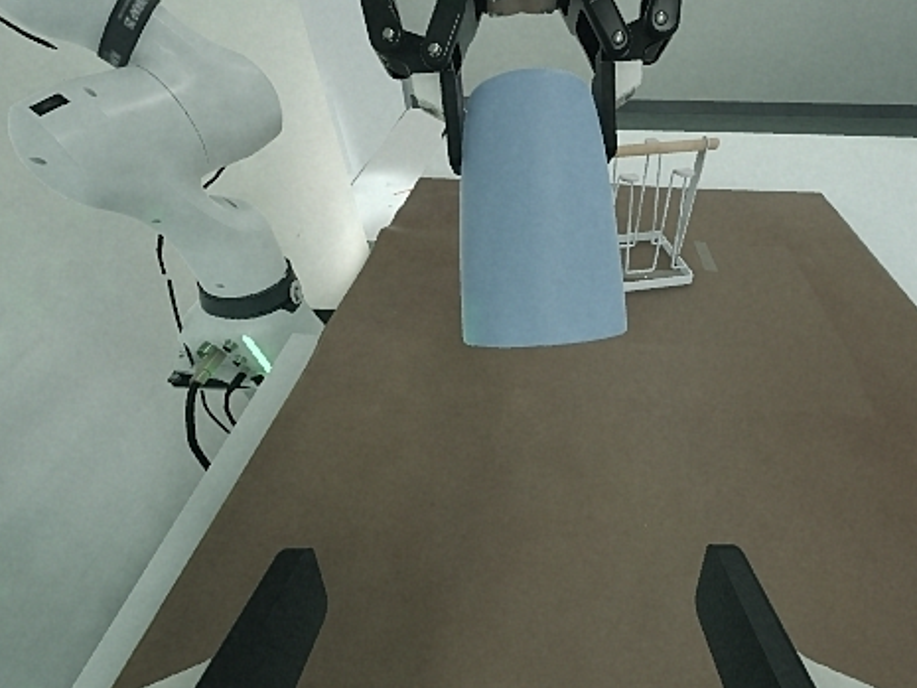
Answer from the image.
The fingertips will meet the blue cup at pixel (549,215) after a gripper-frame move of 1.2 cm to the right, 6.3 cm up and 9.9 cm forward.
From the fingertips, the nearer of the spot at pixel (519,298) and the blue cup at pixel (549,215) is the spot at pixel (519,298).
